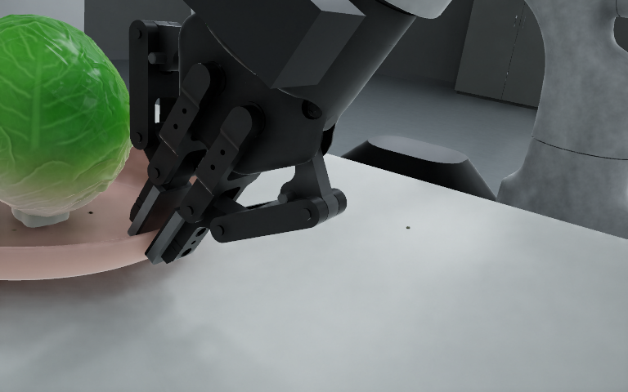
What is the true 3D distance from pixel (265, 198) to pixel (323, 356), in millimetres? 208 millimetres.
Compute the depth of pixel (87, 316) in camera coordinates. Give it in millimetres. 270 millimetres.
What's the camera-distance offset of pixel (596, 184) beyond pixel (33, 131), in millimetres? 323 millimetres.
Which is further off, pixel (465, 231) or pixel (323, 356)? Pixel (465, 231).
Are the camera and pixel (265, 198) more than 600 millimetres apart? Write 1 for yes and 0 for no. 0
